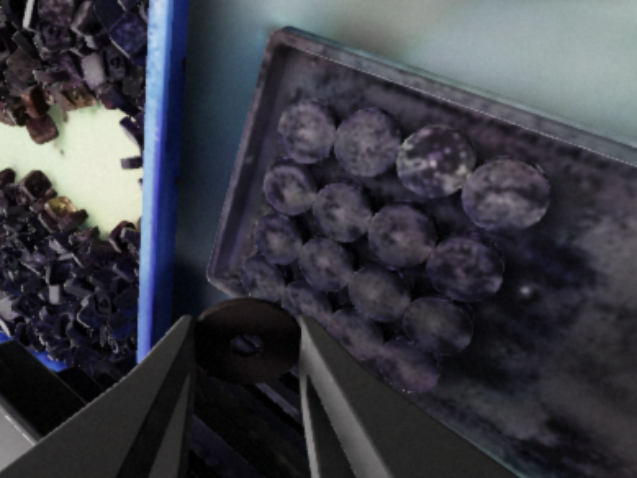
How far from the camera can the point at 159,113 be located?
0.679ft

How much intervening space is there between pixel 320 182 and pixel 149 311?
137mm

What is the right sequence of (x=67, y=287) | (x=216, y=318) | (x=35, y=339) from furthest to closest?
(x=35, y=339), (x=67, y=287), (x=216, y=318)

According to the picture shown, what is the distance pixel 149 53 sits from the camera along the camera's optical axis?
0.20 metres

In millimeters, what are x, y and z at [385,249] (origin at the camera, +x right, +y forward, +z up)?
(28, 205, -4)

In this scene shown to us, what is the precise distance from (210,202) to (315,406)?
0.20m

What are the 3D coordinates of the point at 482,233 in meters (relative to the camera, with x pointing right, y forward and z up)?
(0.067, 0.199, 0.003)

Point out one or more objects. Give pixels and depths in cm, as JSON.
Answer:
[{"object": "black ring", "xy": [249, 320], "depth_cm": 10.5}]

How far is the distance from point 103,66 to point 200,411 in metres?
0.21

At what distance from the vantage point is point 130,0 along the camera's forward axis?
20.7cm

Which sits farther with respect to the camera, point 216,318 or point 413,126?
point 413,126

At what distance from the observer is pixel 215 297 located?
300mm

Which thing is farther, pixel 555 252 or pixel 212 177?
pixel 212 177

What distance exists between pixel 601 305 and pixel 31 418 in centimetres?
21.6

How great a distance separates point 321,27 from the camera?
0.21 metres

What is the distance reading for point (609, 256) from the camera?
0.19 m

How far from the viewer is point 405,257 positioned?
0.666ft

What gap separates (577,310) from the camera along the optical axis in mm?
197
